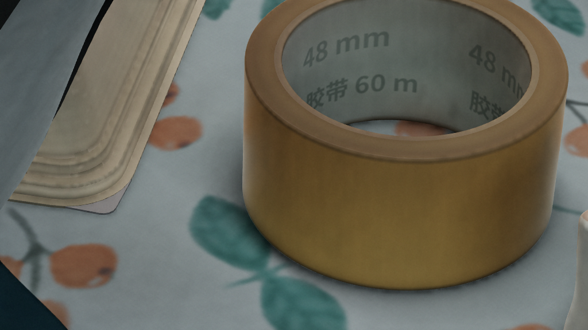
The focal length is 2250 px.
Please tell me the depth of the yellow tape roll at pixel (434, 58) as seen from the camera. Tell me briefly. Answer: Somewhere near 72.5 centimetres.
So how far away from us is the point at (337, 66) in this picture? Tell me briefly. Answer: Looks like 72.3 centimetres.
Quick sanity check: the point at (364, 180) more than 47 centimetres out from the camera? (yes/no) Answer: Yes.
